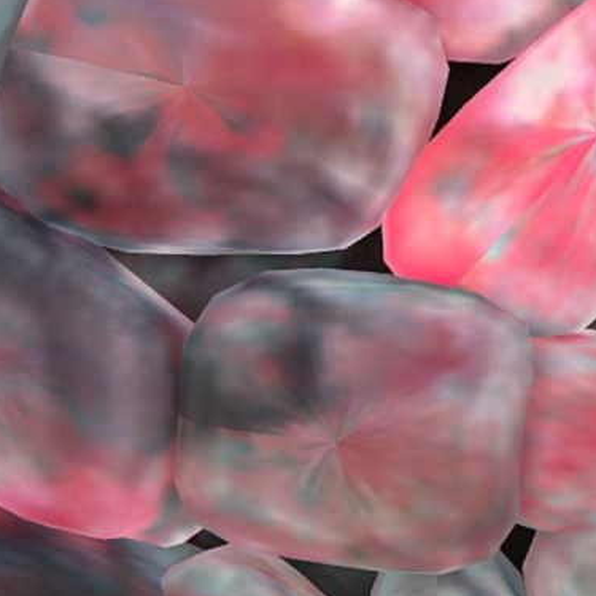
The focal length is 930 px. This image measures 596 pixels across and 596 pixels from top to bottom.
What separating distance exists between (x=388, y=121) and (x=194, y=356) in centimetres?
4.0

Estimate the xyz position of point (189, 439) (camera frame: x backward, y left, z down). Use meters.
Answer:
(-0.121, 0.014, 0.018)

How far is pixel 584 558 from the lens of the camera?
0.364 ft

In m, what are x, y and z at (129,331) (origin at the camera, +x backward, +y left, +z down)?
(-0.124, 0.022, 0.004)

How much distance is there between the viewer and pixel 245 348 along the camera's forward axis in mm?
115

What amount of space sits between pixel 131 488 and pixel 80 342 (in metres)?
0.020

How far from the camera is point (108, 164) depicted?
124 mm

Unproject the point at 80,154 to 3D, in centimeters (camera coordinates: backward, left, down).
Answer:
(-12.4, 2.8, -1.9)

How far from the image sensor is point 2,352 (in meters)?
0.121

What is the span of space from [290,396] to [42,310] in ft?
0.112

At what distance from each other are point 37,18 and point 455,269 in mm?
65

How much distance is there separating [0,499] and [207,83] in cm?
6.0

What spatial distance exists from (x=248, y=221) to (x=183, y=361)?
0.020 meters

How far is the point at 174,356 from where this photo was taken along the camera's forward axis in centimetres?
12.6

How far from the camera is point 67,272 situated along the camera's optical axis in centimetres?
12.5

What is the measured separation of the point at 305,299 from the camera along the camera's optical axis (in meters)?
0.119

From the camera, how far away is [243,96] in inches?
4.79

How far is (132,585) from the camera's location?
12.7 centimetres

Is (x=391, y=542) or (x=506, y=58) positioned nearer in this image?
(x=391, y=542)
